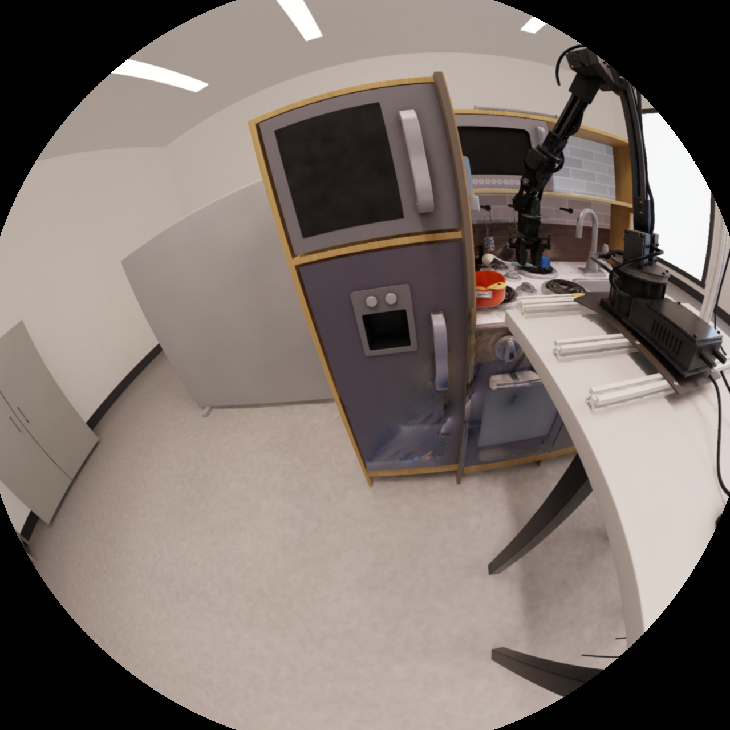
### Camera-to-spot at (284, 413) range (cm)? Digits only.
129.4

### How far does the spot at (580, 275) lie from the point of view of this shot (cm)? Digits only.
57.8

### How far back from the lens is the freezer door seen at (402, 187) (cm)? Digits only.
35.1

### Please report the distance between the lens and the gray fridge door seen at (380, 332). I need it in cm. Digits only.
56.7

### how far between the spot at (639, 321) and the gray fridge door seen at (380, 332)
I need it in cm. Digits only.
47.7

